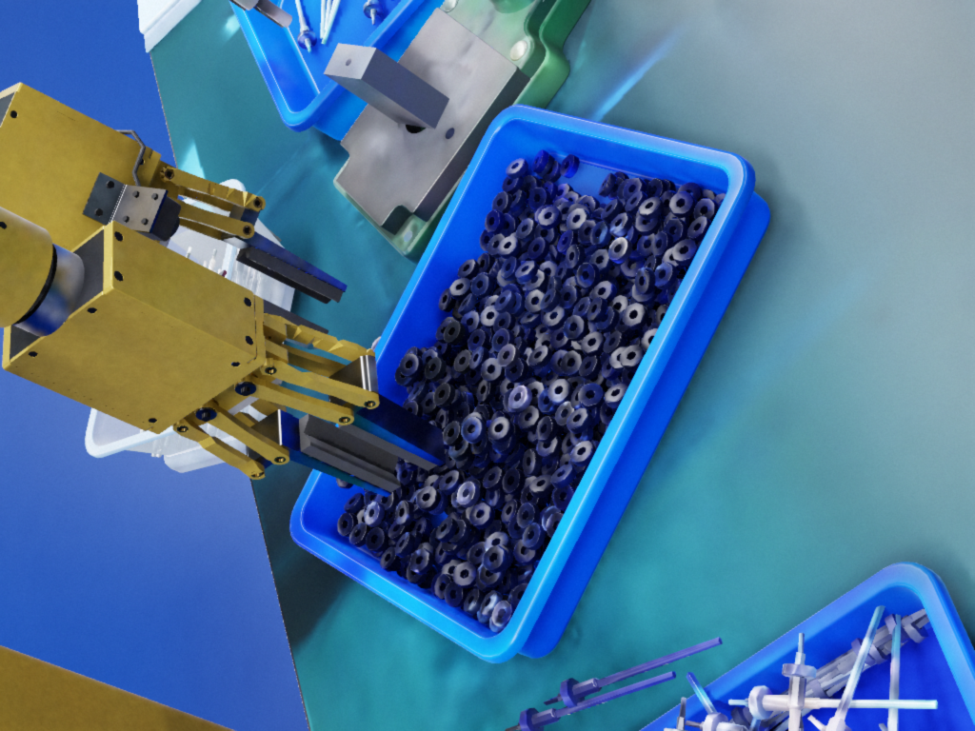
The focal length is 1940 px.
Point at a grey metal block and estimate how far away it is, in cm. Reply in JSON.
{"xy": [360, 71], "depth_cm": 121.1}
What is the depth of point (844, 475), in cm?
94.8
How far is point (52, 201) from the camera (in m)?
1.117
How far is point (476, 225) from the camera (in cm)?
119.7
